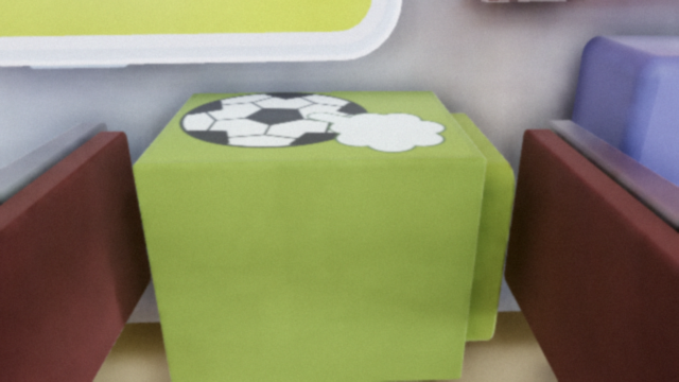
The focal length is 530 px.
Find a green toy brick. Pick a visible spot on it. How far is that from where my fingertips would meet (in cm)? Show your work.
Where the fingertips would meet: at (326, 208), depth ≈ 7.5 cm
Green toy brick: at (310, 191), depth ≈ 5.9 cm
Forward = object depth - fingertip depth = 5.9 - 7.5 = -1.6 cm
Right of the fingertips ≈ -0.1 cm
Down from the fingertips ≈ -0.2 cm
Total distance = √(forward² + right² + down²) = √((-1.6)² + (-0.1)² + (-0.2)²) = 1.6 cm
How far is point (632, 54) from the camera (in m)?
0.072
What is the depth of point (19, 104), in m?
0.084
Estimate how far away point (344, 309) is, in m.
0.066
